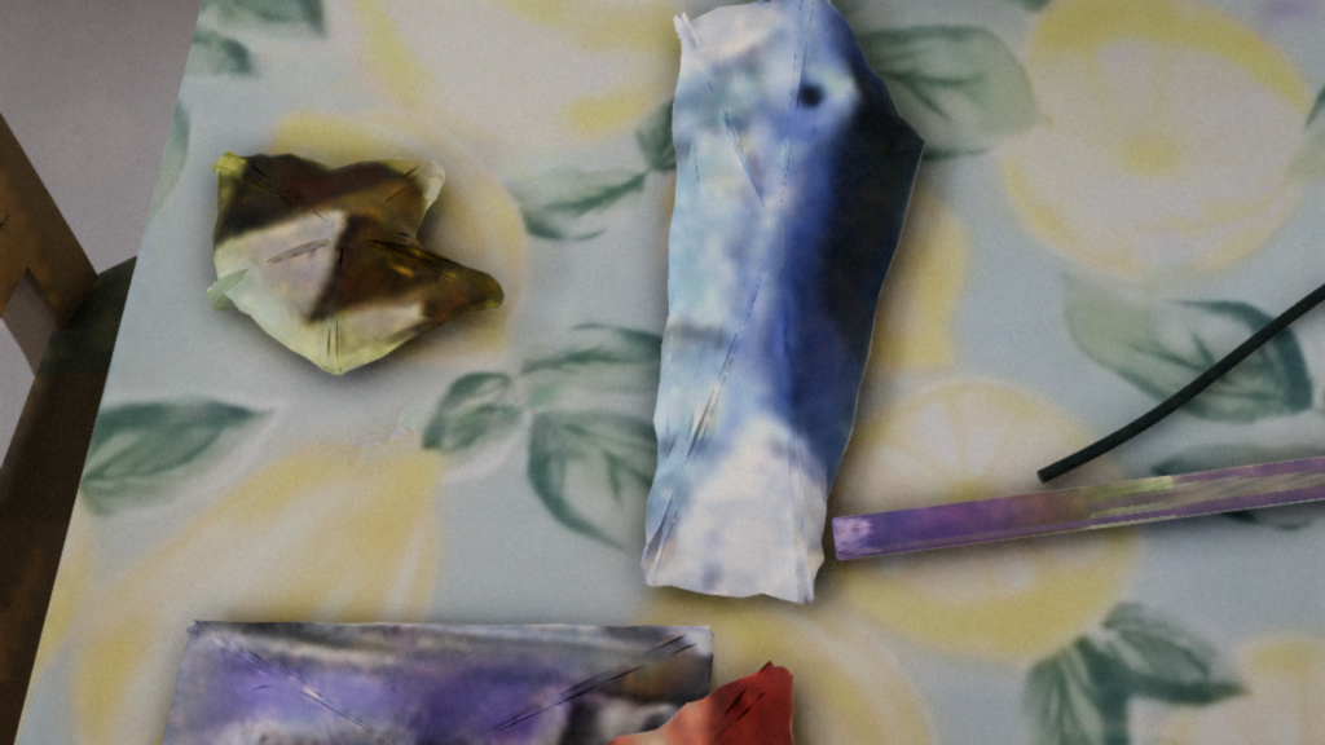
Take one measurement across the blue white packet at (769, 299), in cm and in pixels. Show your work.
Real size ≈ 4.8 cm
Edge pixels: (669, 293), (875, 306)
Apparent size = sqrt((875 - 669)^2 + (306 - 293)^2) = 206 px
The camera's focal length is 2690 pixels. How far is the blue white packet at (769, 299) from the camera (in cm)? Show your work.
Distance from the camera = focal length * real size / apparent size = 2690 * 4.8 / 206 = 62.7 cm
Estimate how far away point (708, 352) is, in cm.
61.2
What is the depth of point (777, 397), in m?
0.60
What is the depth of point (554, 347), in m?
0.63
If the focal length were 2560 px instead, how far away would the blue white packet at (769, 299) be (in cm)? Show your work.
Distance from the camera = focal length * real size / apparent size = 2560 * 4.8 / 206 = 59.7 cm
